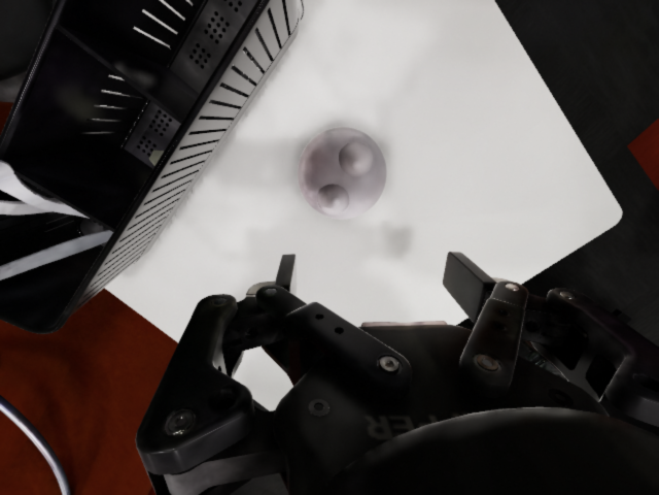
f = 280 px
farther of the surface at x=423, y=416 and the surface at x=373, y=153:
The surface at x=373, y=153
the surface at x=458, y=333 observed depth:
93 mm
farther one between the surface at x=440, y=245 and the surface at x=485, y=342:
The surface at x=440, y=245
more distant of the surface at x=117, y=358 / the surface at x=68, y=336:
The surface at x=117, y=358
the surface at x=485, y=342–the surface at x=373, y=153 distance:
175 mm
